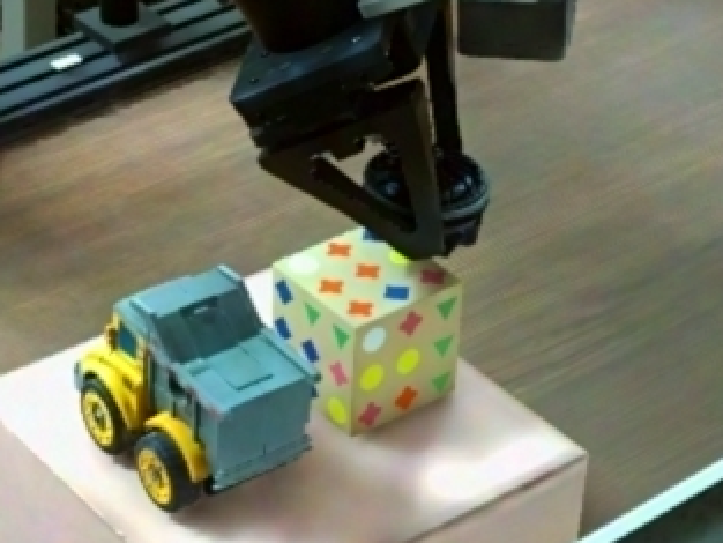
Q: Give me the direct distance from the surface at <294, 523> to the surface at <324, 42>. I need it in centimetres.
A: 18
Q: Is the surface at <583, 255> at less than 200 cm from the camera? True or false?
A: True
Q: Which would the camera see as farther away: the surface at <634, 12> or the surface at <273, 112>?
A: surface at <634, 12>
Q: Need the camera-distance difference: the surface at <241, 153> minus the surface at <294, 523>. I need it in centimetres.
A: 42
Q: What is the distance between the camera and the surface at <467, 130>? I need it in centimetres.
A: 134
